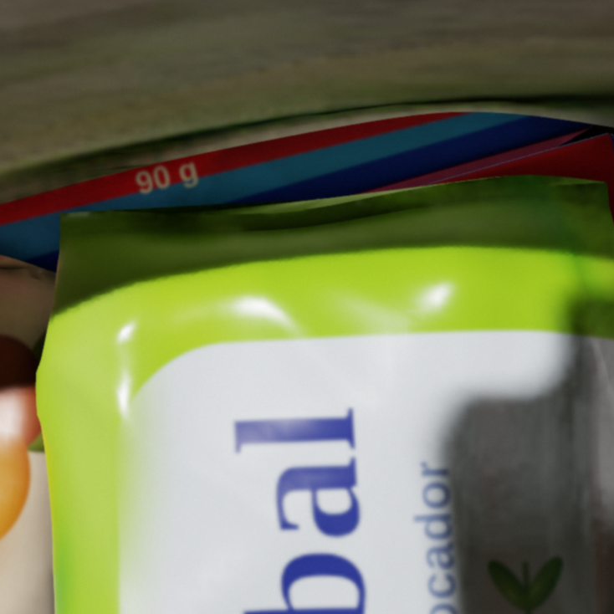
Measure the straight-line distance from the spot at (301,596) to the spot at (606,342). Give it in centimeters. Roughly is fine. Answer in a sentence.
The spot at (606,342) lies at a distance from the spot at (301,596) of about 4 cm.

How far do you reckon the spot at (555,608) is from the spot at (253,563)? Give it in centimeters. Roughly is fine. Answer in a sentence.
The spot at (253,563) lies at a distance from the spot at (555,608) of about 3 cm.

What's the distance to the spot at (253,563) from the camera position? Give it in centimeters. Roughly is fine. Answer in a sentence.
In camera coordinates, the spot at (253,563) has a depth of 10 cm.

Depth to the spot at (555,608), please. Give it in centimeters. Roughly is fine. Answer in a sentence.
The spot at (555,608) has a depth from the camera of 10 cm.

